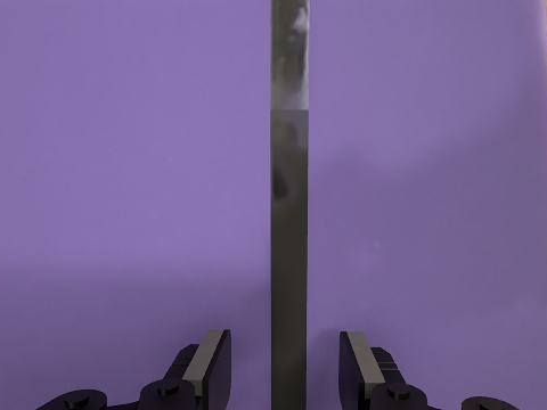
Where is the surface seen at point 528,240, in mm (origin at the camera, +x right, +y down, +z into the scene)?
(86, 12, 160)

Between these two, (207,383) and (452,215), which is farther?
(452,215)

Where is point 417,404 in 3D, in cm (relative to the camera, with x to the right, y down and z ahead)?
(3.1, 4.3, 10.2)

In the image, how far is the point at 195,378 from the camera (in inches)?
4.58

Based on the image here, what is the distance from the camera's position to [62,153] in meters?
0.159

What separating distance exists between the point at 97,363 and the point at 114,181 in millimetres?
65

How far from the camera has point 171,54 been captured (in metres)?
0.154

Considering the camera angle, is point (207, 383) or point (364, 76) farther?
point (364, 76)

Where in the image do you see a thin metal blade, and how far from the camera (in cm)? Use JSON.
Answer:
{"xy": [294, 103], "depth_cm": 15.5}

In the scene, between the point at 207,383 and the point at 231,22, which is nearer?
the point at 207,383

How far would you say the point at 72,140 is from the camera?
0.520ft

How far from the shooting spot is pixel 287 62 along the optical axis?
15.3cm

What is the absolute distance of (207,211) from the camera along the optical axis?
0.528 ft

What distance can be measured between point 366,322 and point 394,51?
0.091m

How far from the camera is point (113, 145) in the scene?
0.159 m

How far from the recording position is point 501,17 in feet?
0.492

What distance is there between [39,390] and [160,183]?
0.284ft

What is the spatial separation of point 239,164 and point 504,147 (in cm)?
8.7
